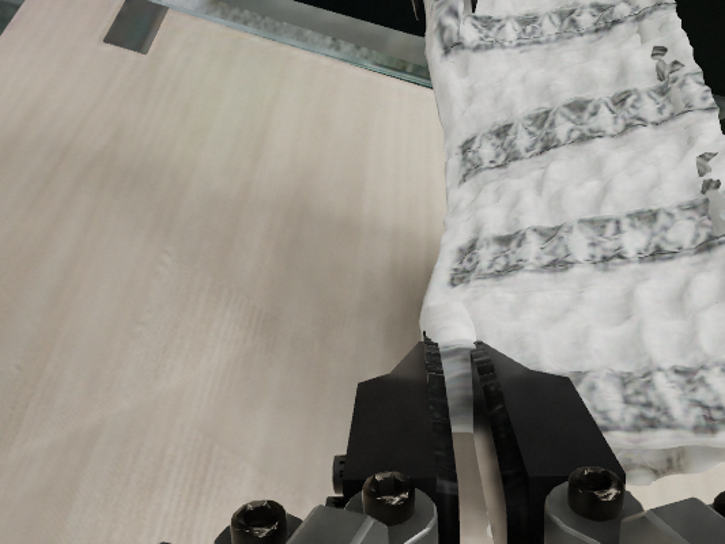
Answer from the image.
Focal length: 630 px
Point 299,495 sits 0.238 m from the camera.
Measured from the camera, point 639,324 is 0.124 m away.
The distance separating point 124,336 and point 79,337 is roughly 0.016 m.
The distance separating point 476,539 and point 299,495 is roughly 0.072 m.
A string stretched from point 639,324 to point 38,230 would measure 0.238 m.
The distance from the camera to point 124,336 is 0.251 m.
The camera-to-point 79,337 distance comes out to 0.247 m.
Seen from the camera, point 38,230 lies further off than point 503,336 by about 0.134 m.
